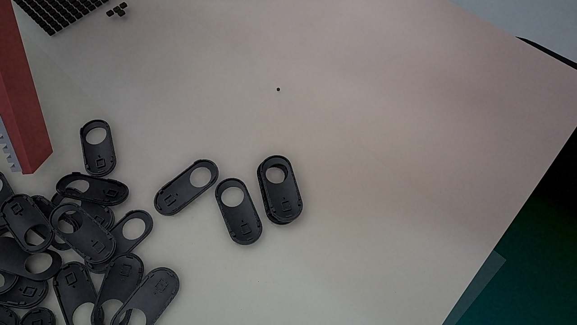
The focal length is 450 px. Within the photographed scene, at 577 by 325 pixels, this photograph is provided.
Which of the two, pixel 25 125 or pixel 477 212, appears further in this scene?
pixel 477 212

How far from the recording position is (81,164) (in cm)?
21.3

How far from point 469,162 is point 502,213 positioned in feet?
0.089

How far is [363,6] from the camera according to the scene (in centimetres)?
26.0

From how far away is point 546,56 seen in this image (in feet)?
0.784

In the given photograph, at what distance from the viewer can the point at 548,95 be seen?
0.743 feet

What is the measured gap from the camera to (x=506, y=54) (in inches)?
9.45

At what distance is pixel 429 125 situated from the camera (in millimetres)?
219

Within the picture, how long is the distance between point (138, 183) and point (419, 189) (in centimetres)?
12.8

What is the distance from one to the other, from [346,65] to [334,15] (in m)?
0.037

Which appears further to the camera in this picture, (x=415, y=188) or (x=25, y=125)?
(x=415, y=188)

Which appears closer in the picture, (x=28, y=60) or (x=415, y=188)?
(x=415, y=188)

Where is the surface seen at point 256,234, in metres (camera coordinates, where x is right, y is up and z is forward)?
(-0.014, -0.030, 0.191)

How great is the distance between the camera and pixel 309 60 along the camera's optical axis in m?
0.241

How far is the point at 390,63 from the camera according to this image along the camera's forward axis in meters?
0.239

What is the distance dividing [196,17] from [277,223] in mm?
136

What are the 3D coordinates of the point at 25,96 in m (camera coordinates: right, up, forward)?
(-0.098, 0.025, 0.170)
